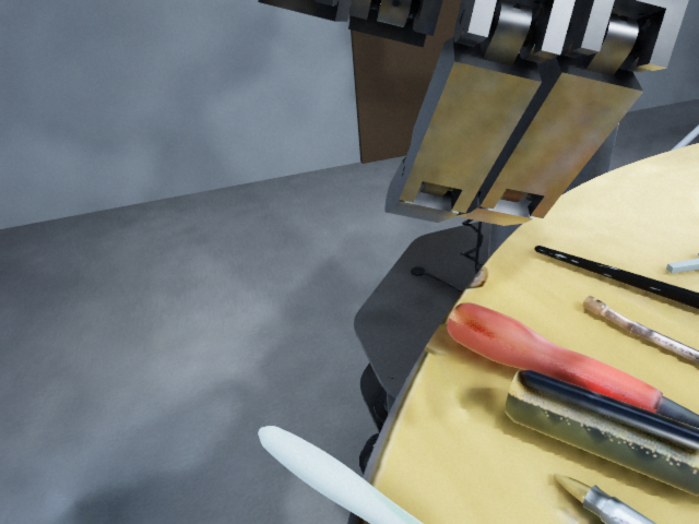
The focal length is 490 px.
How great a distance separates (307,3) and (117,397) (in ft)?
4.560

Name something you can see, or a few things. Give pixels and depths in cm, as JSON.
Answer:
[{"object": "large screwdriver", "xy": [602, 504], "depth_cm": 15.0}, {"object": "black handled paintbrush", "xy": [608, 272], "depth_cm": 25.5}, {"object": "thin silver metal rod", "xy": [602, 310], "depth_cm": 23.2}]

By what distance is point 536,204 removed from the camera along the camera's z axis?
0.570 ft

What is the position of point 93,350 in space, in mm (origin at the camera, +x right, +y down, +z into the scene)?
(-785, 273, 1491)

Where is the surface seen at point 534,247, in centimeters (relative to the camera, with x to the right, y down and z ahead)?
(11.2, -0.9, 29.3)

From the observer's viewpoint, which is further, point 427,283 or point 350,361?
point 350,361

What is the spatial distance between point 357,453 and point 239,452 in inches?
10.86

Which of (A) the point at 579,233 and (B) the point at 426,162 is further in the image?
(A) the point at 579,233

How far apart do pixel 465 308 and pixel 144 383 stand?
4.369 ft

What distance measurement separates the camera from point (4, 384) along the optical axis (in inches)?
54.98

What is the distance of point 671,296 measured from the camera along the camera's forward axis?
0.236 metres

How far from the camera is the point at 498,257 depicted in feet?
0.943

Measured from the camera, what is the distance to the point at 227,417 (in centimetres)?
122.4

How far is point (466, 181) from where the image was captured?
0.163 metres

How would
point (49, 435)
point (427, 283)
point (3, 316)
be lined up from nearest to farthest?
point (427, 283) → point (49, 435) → point (3, 316)

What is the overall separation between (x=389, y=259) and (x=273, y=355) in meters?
0.601

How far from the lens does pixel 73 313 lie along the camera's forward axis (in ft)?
5.473

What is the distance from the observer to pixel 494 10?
0.394 feet
